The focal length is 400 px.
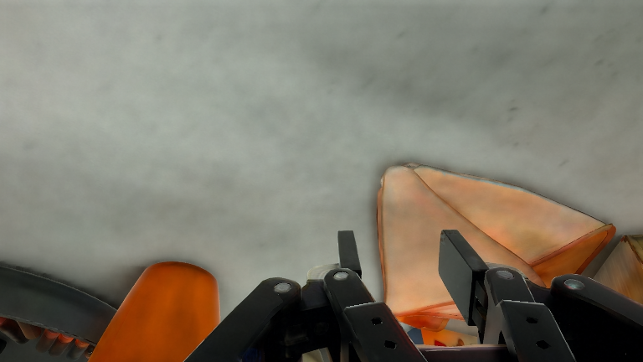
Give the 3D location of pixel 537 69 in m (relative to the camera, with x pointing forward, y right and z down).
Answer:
(0.166, 0.090, -0.047)

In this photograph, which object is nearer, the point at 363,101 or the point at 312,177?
the point at 363,101

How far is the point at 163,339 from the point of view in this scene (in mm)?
210

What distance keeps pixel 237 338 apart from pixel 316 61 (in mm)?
110

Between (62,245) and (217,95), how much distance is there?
154 millimetres

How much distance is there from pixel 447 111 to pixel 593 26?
6.2cm

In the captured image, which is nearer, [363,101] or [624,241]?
[363,101]

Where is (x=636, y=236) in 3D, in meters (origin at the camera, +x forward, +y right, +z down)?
(0.244, 0.194, 0.034)

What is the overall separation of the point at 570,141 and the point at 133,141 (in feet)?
0.692

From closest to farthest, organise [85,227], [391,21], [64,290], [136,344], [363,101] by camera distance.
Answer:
[391,21]
[363,101]
[136,344]
[85,227]
[64,290]

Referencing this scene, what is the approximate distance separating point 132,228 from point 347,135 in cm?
14.0

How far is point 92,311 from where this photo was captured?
0.877ft

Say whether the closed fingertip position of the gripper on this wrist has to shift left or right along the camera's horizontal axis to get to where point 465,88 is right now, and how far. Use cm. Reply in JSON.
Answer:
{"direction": "right", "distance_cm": 3.0}

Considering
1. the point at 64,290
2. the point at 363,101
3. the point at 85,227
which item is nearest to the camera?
the point at 363,101

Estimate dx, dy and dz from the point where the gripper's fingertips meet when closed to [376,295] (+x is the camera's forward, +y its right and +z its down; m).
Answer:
(0.118, 0.008, 0.054)

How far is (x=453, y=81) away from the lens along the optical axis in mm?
169

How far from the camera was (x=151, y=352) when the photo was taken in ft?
0.665

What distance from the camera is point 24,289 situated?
0.244m

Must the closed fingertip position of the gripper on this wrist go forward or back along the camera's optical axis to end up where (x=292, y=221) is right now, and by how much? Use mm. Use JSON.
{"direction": "forward", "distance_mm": 58}

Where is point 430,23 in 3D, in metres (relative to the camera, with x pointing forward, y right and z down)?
(0.151, 0.042, -0.060)

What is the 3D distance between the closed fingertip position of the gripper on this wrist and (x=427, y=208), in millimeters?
51

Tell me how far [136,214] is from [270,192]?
79 mm

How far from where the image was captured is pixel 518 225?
22.9cm

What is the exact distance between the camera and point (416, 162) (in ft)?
0.659

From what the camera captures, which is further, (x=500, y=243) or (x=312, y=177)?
(x=500, y=243)

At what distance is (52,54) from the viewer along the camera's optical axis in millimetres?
157

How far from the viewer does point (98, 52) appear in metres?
0.157
